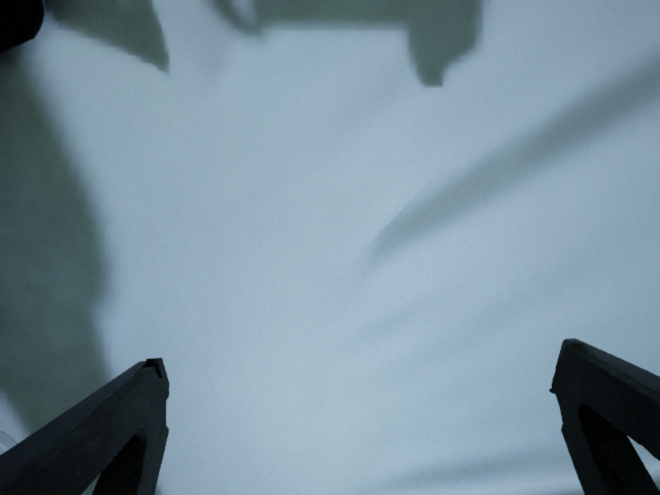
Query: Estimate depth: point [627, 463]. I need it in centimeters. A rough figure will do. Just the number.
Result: 8
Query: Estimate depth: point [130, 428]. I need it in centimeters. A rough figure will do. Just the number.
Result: 8
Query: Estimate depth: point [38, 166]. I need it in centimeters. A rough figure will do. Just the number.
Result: 18
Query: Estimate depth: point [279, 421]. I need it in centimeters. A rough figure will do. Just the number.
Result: 23
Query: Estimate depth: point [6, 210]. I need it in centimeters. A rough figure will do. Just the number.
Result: 19
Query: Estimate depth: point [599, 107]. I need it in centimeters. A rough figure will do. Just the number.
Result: 14
